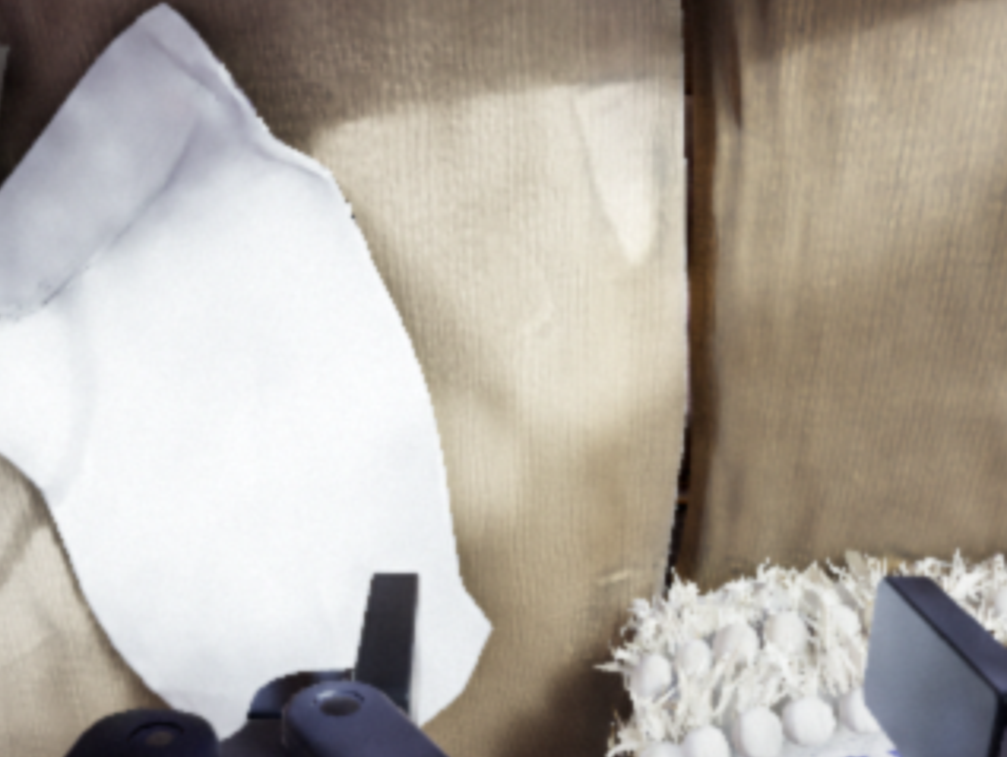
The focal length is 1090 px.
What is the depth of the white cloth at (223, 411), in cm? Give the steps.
Real size ≈ 29.0 cm
Edges: (10, 174), (465, 682)
Apparent size = √((465 - 10)² + (682 - 174)²) = 682 px
Depth = focal length · real size / apparent size = 1090 · 29.0 / 682 = 46.3 cm
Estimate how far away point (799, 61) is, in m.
0.42
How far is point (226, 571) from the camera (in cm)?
49.5
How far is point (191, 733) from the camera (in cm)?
10.9
